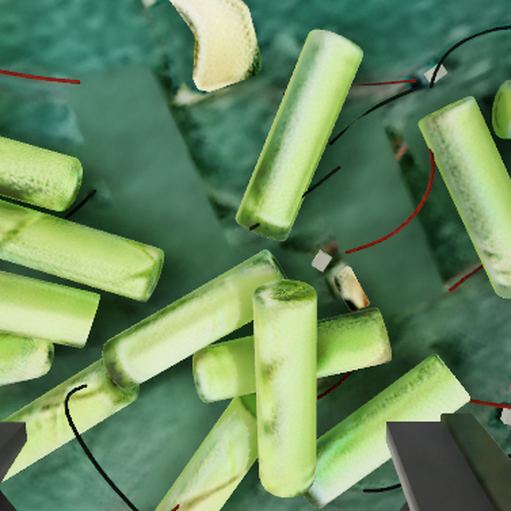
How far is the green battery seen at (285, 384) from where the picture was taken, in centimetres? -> 10.7 cm.
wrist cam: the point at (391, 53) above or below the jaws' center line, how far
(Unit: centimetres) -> 7.0 cm up.
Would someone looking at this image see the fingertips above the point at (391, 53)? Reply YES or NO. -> NO.
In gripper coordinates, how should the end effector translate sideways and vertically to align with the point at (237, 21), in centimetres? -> 0.1 cm left and 7.7 cm up.
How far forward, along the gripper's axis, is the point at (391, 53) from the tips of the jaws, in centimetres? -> 7.1 cm.
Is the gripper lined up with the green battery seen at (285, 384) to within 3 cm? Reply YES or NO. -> YES.
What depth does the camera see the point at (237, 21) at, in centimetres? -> 11.9 cm.
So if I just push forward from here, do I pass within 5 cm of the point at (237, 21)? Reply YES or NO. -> NO.
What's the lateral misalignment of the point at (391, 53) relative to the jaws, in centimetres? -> 3.9 cm right.
